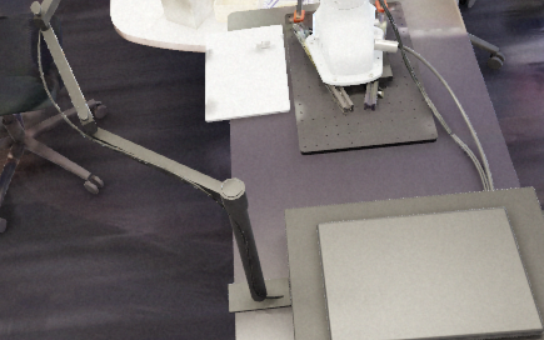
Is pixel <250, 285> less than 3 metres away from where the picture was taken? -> yep
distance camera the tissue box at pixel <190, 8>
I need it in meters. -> From where the picture was taken, the tissue box at pixel <190, 8> is about 1.9 metres away.
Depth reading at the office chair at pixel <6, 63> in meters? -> The office chair at pixel <6, 63> lies at roughly 2.2 metres from the camera.
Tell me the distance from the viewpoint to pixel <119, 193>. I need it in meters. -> The estimated depth of pixel <119, 193> from the camera is 2.6 metres.
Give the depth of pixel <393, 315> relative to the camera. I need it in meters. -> From the lens, pixel <393, 315> is about 1.1 metres away.
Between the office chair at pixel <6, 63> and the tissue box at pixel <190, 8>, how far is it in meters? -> A straight line from the tissue box at pixel <190, 8> to the office chair at pixel <6, 63> would be 0.8 metres long.
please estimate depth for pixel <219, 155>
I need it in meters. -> The estimated depth of pixel <219, 155> from the camera is 2.6 metres.
